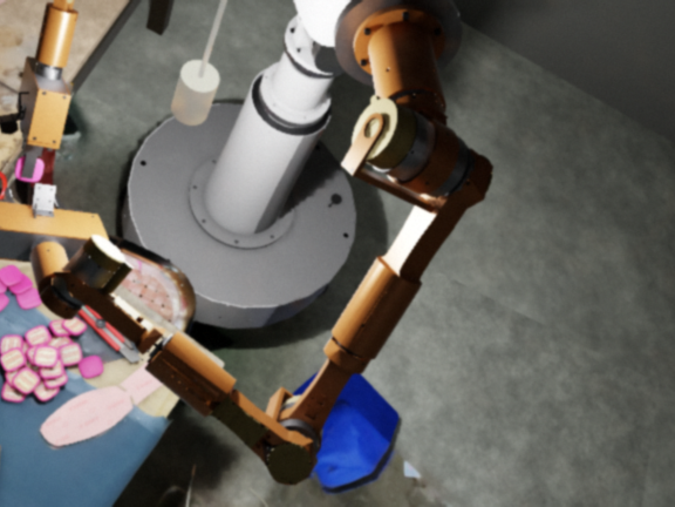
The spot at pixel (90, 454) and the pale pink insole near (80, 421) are 0.06 m apart.
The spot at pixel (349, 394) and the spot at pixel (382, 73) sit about 1.27 m from each other.
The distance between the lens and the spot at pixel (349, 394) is 2.12 m.
